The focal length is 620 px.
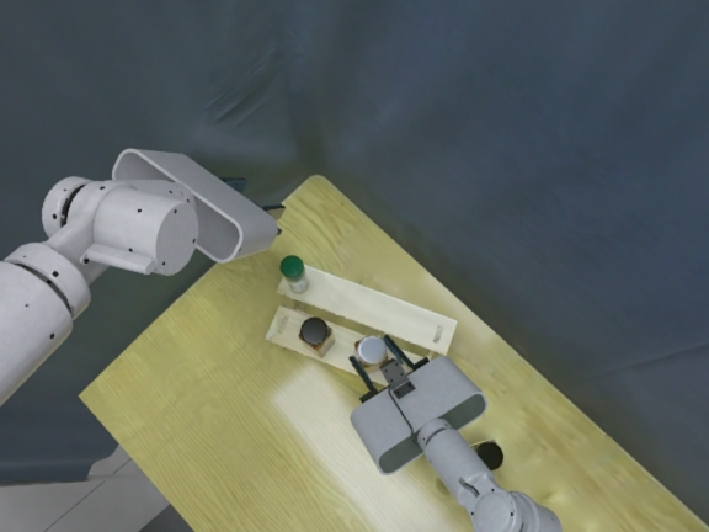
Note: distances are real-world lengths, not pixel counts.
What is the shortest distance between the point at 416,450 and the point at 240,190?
0.403m

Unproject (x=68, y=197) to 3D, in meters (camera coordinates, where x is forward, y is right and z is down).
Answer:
(0.484, -0.220, -0.052)

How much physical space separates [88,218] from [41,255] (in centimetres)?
5.0

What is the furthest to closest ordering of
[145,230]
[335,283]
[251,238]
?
[335,283]
[251,238]
[145,230]

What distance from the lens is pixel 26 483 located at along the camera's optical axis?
119.9 centimetres

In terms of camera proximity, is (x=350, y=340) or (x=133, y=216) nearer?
(x=133, y=216)

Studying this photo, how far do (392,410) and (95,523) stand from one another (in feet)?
4.239

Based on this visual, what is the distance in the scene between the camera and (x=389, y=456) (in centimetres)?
76.2

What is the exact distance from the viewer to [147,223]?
17.97 inches

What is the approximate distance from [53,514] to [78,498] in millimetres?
74

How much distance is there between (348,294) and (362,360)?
0.458 ft

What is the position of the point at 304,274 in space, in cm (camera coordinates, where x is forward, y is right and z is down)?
(93.9, -7.5, 1.2)

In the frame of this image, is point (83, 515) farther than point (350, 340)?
Yes

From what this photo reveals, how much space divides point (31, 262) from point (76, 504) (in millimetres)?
1564

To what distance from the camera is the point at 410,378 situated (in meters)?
0.830

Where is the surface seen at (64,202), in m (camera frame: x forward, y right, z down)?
(0.482, -0.222, -0.049)

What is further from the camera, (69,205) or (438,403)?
(438,403)

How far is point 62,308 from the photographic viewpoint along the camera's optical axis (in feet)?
1.366

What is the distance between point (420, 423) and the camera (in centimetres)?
76.6

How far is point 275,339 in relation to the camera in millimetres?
1049

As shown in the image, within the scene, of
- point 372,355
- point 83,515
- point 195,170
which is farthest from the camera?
point 83,515

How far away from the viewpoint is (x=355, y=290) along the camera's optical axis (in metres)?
1.006

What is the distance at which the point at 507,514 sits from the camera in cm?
64.7
